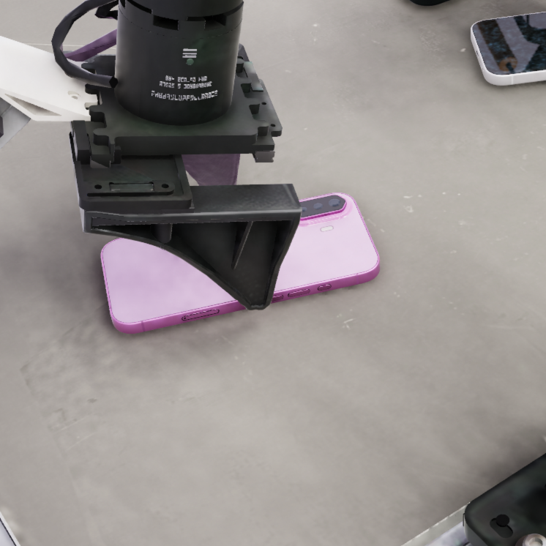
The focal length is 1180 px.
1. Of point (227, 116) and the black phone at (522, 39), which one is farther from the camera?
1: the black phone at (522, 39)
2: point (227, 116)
1
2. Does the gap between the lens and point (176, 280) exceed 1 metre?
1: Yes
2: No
2
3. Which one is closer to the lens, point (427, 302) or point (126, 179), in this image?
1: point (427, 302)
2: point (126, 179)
2
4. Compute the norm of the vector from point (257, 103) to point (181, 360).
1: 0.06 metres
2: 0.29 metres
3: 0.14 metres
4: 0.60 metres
3
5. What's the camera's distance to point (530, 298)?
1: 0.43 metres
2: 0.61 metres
2
